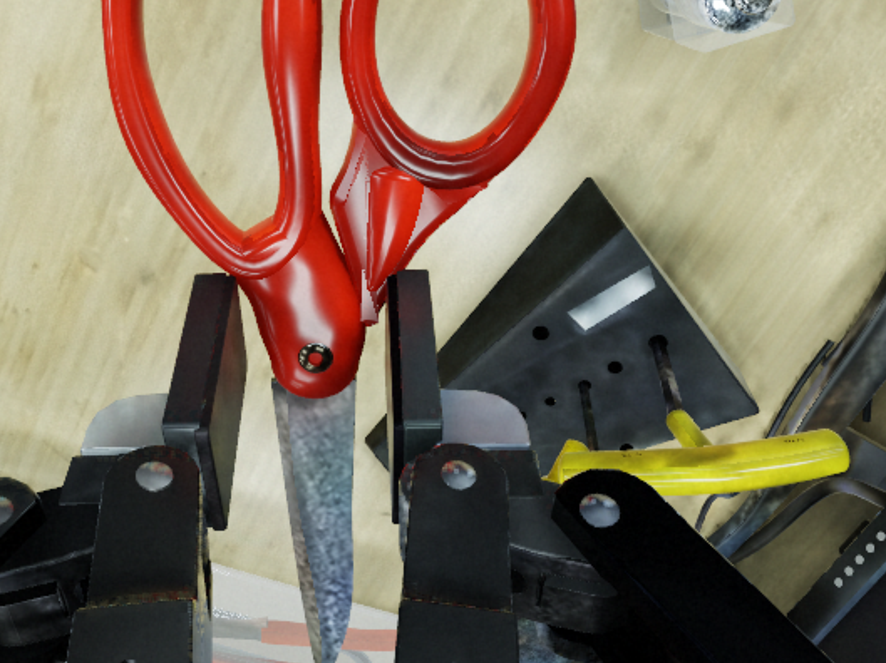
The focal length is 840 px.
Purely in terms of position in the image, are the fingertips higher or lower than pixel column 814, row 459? higher
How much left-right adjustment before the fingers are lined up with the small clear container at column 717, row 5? right: 5.8 in
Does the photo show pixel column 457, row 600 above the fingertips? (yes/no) no
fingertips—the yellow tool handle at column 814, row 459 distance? approximately 9.8 in
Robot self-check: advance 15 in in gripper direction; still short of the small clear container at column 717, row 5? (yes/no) no
